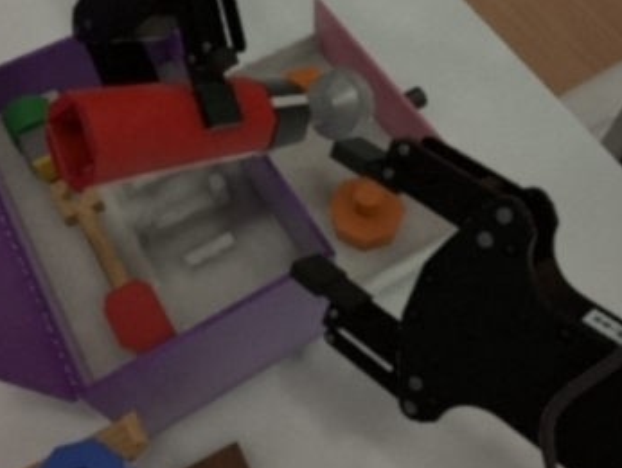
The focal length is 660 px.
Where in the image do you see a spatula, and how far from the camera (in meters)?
[137, 324], 0.349 meters

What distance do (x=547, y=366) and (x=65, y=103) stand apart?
182mm

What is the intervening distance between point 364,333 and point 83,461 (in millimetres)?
112

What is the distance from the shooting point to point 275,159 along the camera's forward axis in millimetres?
500

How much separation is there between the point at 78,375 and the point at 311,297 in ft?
0.42

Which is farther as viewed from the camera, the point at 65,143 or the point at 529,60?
the point at 529,60

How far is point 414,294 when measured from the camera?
0.23m

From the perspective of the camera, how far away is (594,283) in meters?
0.46

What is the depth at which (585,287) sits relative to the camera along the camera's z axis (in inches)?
18.19

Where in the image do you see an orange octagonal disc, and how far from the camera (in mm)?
[378, 225], 454 mm

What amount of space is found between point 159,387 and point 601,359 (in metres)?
0.23

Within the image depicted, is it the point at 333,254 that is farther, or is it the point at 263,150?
the point at 333,254

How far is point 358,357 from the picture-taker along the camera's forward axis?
252mm

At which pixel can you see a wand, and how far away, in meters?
(333, 103), 0.338 meters

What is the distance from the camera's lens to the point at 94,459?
0.24 m

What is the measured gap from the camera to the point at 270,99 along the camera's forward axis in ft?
0.95

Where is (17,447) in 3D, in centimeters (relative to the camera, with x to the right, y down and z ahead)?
(-18.2, 13.1, 41.7)

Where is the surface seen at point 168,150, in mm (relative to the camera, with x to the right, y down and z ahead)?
(-54, -32, 249)

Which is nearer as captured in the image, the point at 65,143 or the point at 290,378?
the point at 65,143

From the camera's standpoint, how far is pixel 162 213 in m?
0.40
